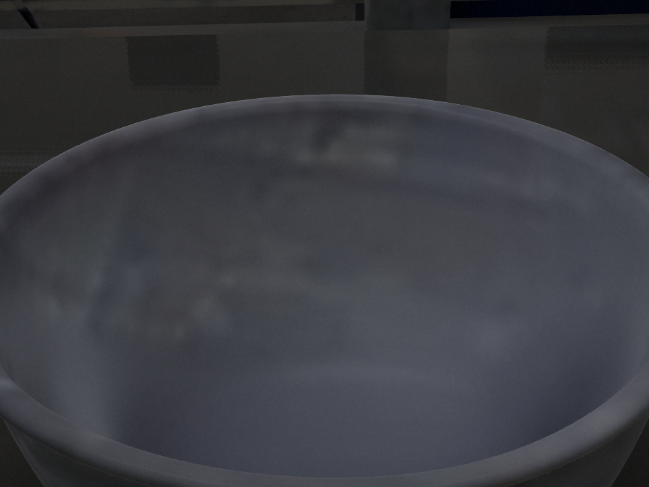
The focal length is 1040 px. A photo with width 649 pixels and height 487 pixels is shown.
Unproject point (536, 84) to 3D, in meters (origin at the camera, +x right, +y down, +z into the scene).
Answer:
(0.088, -0.066, 0.426)

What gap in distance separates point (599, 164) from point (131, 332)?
10.3cm

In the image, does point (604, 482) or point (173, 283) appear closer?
point (604, 482)

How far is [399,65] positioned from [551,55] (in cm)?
6.8

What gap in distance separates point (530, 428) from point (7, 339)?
104mm

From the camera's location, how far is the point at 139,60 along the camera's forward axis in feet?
1.501

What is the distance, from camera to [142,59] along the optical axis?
459mm

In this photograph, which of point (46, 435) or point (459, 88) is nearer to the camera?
point (46, 435)

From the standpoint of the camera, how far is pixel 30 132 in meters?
0.392

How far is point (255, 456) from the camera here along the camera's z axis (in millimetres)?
219

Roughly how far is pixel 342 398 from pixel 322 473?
0.022 metres

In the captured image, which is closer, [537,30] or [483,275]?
[483,275]

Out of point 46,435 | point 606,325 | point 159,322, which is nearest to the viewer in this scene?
point 46,435

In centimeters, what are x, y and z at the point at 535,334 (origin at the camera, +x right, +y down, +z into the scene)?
(4.5, 1.9, 21.9)

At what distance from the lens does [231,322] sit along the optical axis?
236mm

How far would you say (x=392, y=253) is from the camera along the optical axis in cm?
24.0

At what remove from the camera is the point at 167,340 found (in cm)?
22.7

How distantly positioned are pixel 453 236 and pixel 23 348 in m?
0.098

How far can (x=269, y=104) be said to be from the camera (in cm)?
23.2

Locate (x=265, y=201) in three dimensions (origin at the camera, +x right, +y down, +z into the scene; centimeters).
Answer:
(-1.4, -1.0, 23.7)

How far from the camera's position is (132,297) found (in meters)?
0.221

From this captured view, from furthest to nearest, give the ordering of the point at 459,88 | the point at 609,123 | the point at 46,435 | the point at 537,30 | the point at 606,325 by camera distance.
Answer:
the point at 537,30 → the point at 459,88 → the point at 609,123 → the point at 606,325 → the point at 46,435

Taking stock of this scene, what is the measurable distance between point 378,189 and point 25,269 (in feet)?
0.273
